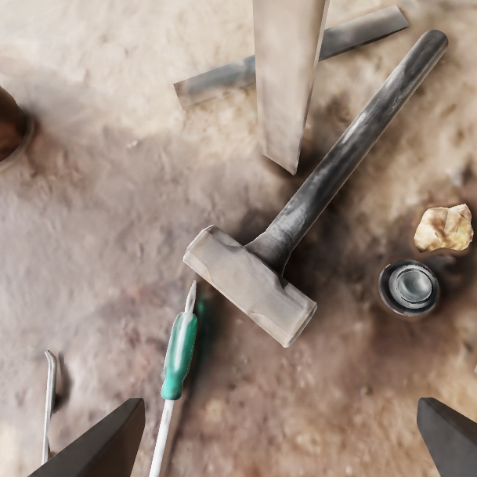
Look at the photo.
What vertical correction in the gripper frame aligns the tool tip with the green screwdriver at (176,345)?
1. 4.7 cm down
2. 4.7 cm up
1. 4.7 cm down

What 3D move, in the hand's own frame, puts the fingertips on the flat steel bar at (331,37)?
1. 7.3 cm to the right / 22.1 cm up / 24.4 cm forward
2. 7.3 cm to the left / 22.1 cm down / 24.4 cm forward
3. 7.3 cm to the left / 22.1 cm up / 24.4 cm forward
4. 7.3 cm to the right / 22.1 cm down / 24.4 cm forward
1. 7.3 cm to the right / 22.1 cm up / 24.4 cm forward

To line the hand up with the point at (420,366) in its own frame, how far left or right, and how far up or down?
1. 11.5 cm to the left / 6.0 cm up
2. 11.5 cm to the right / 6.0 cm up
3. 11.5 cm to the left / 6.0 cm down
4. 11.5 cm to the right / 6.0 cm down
4. 11.5 cm to the right / 6.0 cm down

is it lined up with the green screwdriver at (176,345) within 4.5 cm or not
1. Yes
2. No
2. No

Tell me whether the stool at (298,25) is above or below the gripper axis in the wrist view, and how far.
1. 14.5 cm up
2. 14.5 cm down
1. 14.5 cm up

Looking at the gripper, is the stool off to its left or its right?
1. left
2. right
2. right

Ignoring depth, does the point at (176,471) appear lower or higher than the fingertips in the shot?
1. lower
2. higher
1. lower

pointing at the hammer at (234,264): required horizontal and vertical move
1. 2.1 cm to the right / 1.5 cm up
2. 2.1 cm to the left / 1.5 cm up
2. 2.1 cm to the left / 1.5 cm up

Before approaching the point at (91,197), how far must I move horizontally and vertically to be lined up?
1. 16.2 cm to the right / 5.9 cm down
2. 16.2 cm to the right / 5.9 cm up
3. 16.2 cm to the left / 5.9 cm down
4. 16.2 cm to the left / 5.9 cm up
4. 16.2 cm to the left / 5.9 cm up

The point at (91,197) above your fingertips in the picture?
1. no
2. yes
2. yes

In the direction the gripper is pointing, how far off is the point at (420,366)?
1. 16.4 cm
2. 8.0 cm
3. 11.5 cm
3. 11.5 cm

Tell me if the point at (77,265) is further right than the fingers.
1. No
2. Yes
1. No

